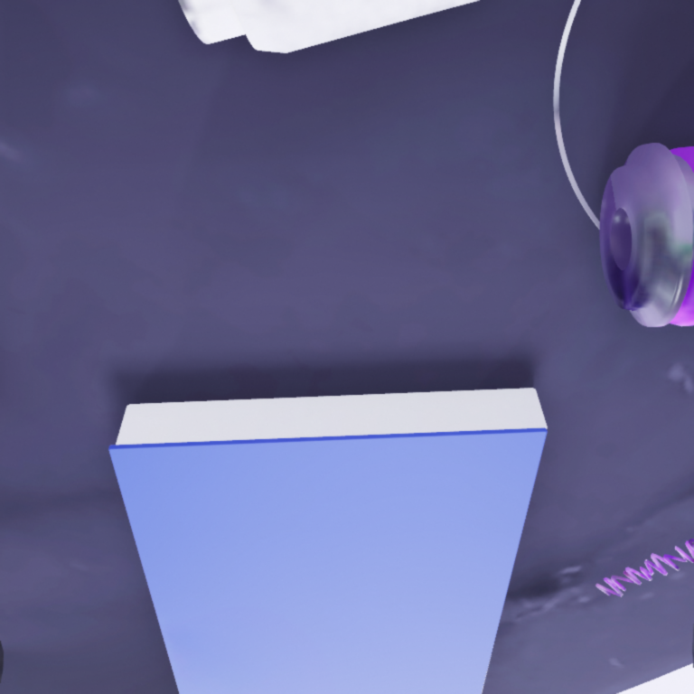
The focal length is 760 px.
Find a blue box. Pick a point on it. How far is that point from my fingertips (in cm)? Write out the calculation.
Where the fingertips would meet: at (342, 612), depth: about 10.1 cm
Blue box: at (334, 584), depth: about 13.0 cm
Forward = object depth - fingertip depth = 13.0 - 10.1 = 2.9 cm
Right of the fingertips: about -0.1 cm
Down from the fingertips: about 0.5 cm
Distance = sqrt(forward^2 + right^2 + down^2) = sqrt(2.9^2 + (-0.1)^2 + 0.5^2) = 2.9 cm
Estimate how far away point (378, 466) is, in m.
0.111
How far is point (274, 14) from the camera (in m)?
0.062
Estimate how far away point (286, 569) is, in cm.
12.7
